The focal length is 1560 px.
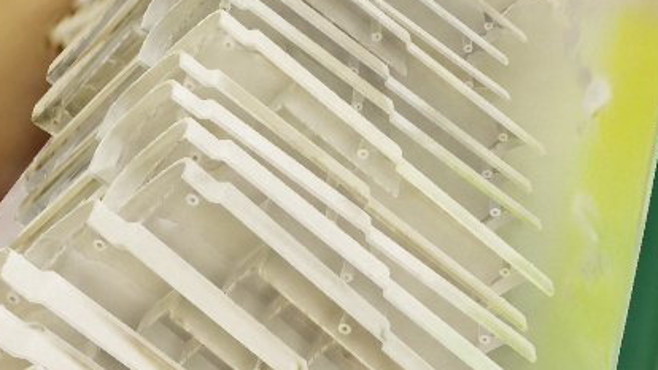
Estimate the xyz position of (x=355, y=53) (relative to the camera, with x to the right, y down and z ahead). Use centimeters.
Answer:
(1.3, -6.3, 75.7)

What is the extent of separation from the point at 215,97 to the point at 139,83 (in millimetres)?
34

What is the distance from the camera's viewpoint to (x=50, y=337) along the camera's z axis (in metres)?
0.538

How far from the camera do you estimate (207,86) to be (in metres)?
0.660

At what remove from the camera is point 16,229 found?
34.42 inches

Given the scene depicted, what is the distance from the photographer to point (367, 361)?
620 millimetres

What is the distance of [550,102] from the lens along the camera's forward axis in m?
0.941

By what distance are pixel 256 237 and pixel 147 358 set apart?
0.274 feet

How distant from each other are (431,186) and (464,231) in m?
0.044

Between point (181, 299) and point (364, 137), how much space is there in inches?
5.60

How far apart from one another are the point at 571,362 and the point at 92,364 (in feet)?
0.940

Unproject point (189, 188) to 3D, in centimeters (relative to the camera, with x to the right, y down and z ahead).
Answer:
(-5.5, 0.1, 62.0)

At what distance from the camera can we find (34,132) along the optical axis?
0.978 metres

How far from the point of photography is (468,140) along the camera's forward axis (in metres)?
0.786

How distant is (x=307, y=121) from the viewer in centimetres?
70.7

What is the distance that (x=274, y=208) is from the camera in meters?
0.642

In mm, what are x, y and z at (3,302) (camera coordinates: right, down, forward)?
(-124, 45, 591)
